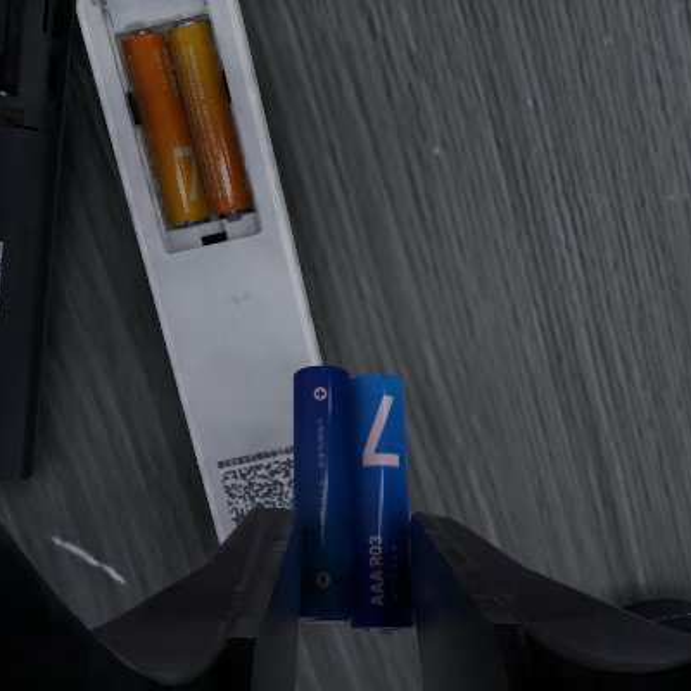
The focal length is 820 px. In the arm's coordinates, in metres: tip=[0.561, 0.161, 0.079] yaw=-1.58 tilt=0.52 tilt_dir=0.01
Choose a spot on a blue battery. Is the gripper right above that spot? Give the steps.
Blue battery: pixel (330, 427)
Where the gripper would land: (352, 470)
Offset right in the image: about -0.004 m
Offset up in the image: about 0.008 m
Image right, in the arm's axes = (cos(yaw), sin(yaw)) = (cos(-1.58), sin(-1.58)) = (-0.009, -1.000)
Image up, in the arm's axes = (-sin(yaw), cos(yaw)) = (1.000, -0.009)
Move = offset right * image right + offset up * image up = -0.004 * (-0.009, -1.000) + 0.008 * (1.000, -0.009) = (0.008, 0.004) m
Target = tip + move = (0.561, 0.161) + (0.008, 0.004) = (0.569, 0.165) m
Distance to move = sqrt(0.008^2 + 0.004^2) = 0.009 m
Lined up (within 0.02 m)? 0.009 < 0.02, so yes
